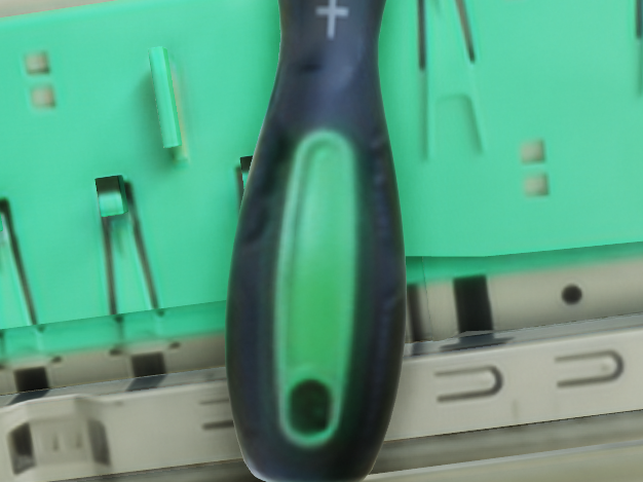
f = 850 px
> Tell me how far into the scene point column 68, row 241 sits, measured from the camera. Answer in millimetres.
173
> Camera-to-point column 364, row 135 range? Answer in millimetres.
148
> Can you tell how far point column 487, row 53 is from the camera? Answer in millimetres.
167
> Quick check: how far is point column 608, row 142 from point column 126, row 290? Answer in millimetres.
101
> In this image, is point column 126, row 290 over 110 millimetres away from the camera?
Yes.
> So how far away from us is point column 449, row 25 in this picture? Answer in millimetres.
167
